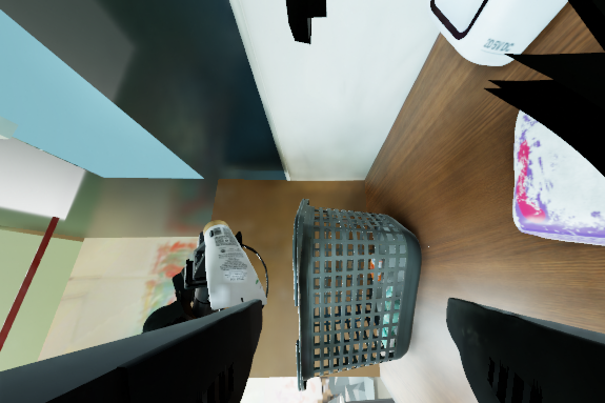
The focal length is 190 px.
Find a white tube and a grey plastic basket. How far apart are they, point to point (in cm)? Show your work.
White tube: at (224, 267), depth ~ 29.1 cm
Grey plastic basket: at (395, 237), depth ~ 42.1 cm
Difference across the image ~ 29.8 cm
Depth difference = 42.1 - 29.1 = 13.0 cm
Total distance = sqrt(difference across the image**2 + depth difference**2) = sqrt(29.8**2 + 13.0**2) = 32.5 cm
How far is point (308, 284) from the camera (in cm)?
39.0
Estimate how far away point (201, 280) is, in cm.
36.1
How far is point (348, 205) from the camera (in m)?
0.930
